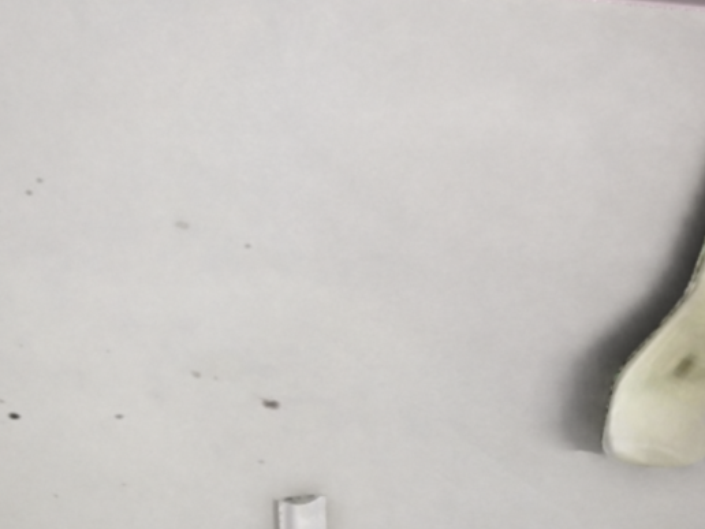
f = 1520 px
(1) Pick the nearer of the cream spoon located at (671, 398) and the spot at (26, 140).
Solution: The spot at (26, 140).
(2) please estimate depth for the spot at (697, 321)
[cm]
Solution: Somewhere near 41.2 centimetres.
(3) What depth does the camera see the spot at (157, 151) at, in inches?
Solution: Roughly 14.7 inches from the viewpoint.
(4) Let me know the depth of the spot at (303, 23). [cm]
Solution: I'd estimate 35.4 centimetres.
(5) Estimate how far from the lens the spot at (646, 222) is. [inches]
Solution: The camera is 15.5 inches from the spot at (646, 222).
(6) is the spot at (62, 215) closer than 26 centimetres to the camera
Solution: no
